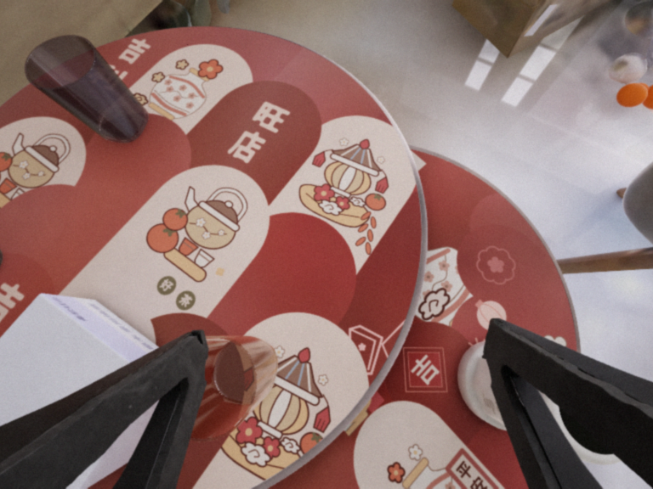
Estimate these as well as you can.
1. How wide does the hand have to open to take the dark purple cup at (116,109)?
6.8 cm
